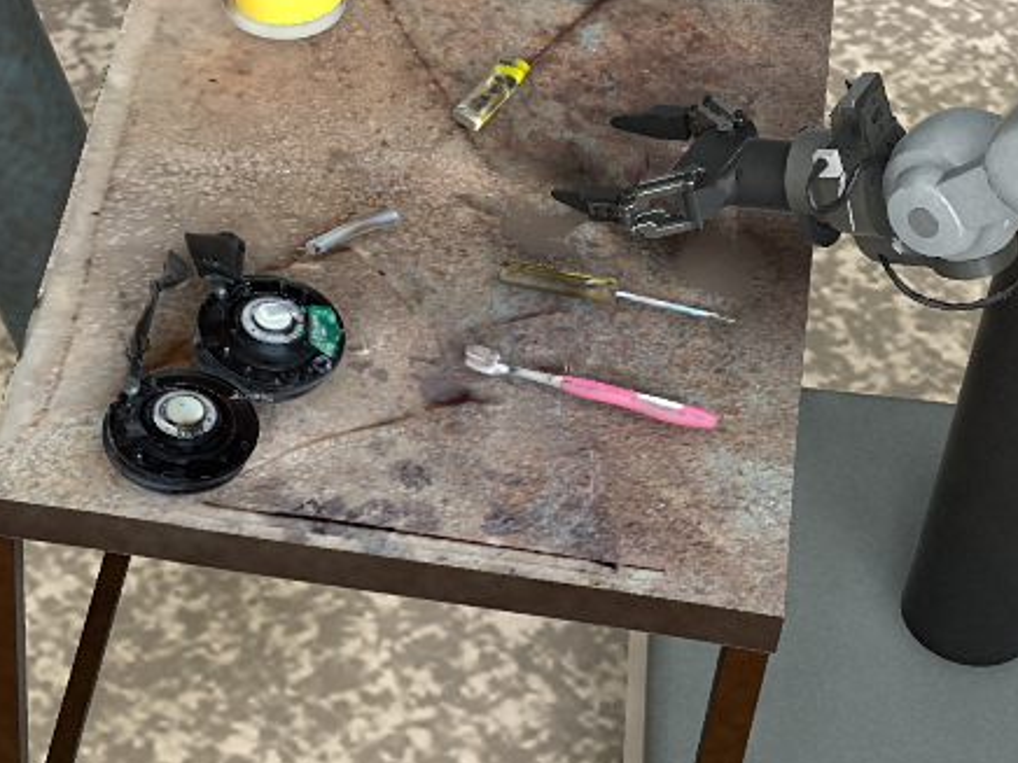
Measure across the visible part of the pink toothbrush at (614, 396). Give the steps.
True size ≈ 19.2 cm
Endpoints: (464, 354), (716, 425)
Apparent size = √((716 - 464)² + (425 - 354)²) = 262 px
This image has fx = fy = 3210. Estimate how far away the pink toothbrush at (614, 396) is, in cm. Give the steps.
Depth = focal length · true size / apparent size = 3210 · 19.2 / 262 = 235.2 cm
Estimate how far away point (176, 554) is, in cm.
225.2
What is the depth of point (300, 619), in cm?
327.3
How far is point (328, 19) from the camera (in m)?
2.615
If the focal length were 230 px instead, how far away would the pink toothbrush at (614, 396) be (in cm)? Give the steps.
Depth = focal length · true size / apparent size = 230 · 19.2 / 262 = 16.9 cm
